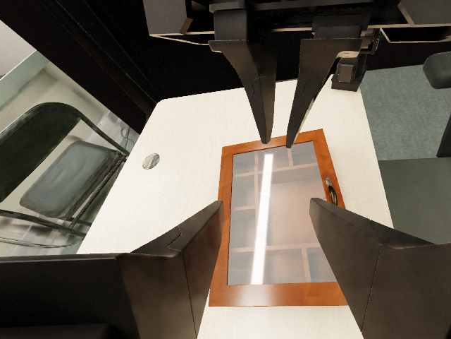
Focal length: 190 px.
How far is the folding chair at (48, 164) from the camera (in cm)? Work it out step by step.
Real span ≈ 44.6 cm
Edge pixels: (19, 219), (78, 110)
Span in the image = √((78 - 19)² + (219 - 110)²) = 124 px
Depth = focal length × real span / span in the image = 190 × 44.6 / 124 = 68.3 cm
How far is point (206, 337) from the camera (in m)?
0.28
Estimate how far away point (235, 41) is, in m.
0.11
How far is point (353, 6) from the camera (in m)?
0.10
